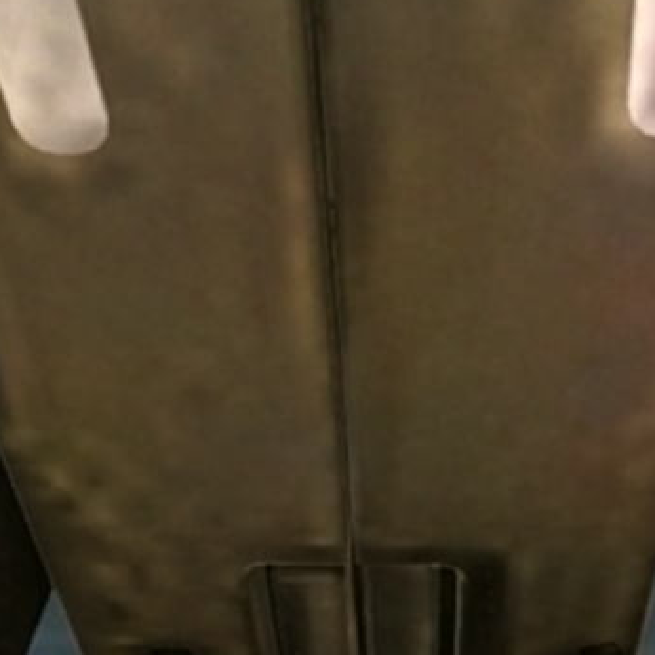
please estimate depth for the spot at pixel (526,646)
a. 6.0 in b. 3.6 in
b
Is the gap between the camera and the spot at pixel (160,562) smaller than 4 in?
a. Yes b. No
a
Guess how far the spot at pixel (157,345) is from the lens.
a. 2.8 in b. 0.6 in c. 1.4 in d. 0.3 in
a
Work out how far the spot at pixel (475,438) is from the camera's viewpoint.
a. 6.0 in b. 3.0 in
b
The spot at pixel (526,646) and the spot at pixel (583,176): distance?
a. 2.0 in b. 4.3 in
a
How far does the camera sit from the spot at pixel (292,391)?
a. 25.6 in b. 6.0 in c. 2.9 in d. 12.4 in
c
